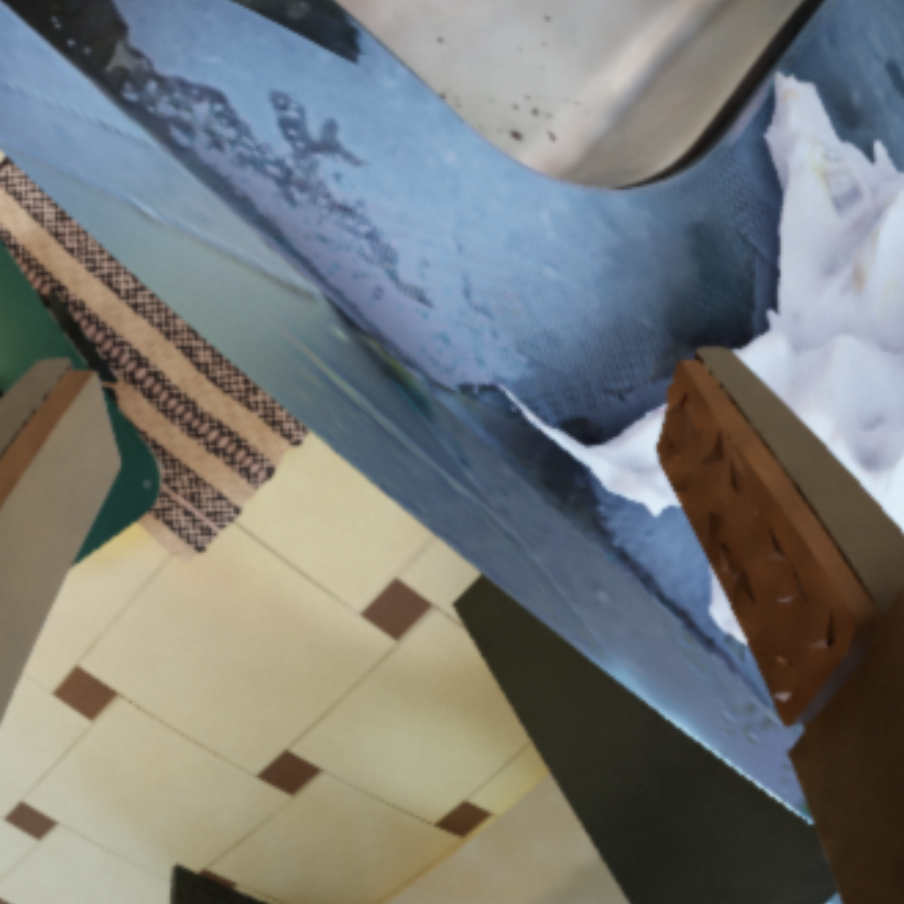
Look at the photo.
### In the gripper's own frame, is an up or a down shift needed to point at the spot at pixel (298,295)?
down

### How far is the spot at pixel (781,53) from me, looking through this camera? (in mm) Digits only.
266

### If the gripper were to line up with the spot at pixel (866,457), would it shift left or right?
right

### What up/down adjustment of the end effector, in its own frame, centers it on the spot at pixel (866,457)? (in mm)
115 down

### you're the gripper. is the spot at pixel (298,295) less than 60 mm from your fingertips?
no

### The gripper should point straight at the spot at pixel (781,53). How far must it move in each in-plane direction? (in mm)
196 right, then 44 up

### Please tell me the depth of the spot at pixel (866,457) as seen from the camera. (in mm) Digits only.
242

